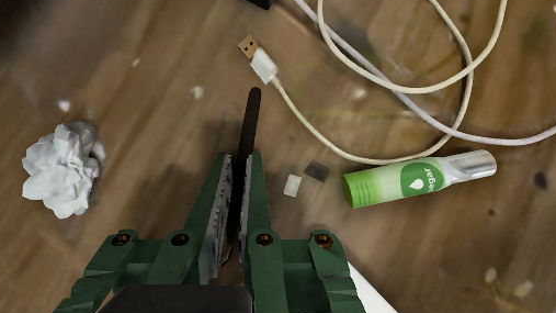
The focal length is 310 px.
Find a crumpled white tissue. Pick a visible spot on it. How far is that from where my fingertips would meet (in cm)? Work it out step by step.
Where the fingertips would meet: pixel (239, 173), depth ≈ 18.0 cm
Crumpled white tissue: pixel (63, 181), depth ≈ 17.0 cm
Ahead = object depth − fingertip depth = 17.0 − 18.0 = -1.0 cm
Right of the fingertips ≈ -9.6 cm
Down from the fingertips ≈ 0.3 cm
Distance = √(ahead² + right² + down²) = √((-1.0)² + (-9.6)² + 0.3²) = 9.7 cm
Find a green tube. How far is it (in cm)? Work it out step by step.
Position in the image: (385, 185)
Opposite edges: (343, 192), (495, 160)
Apparent size = √((495 − 343)² + (192 − 160)²) = 155 px
True size ≈ 8.6 cm
Depth = focal length × true size ÷ apparent size = 310 × 8.6 ÷ 155 = 17.2 cm
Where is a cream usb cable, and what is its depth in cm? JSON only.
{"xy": [479, 59], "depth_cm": 17.0}
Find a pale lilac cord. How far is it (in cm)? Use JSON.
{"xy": [405, 100], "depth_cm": 17.9}
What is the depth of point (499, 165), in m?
0.19
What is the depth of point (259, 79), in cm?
19.8
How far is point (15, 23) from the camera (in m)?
0.20
